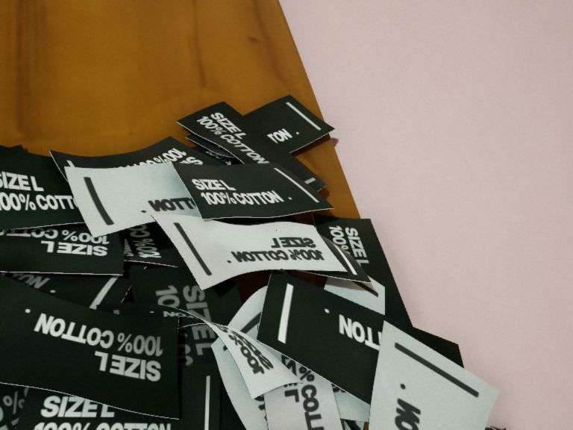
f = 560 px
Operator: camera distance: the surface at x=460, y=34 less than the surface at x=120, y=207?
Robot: no
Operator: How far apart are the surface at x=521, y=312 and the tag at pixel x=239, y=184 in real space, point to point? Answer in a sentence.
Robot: A straight line from the surface at x=521, y=312 to the tag at pixel x=239, y=184 would be 15.3 centimeters long.
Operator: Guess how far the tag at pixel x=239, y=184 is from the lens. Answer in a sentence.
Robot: The distance between the lens and the tag at pixel x=239, y=184 is 29.4 centimeters.
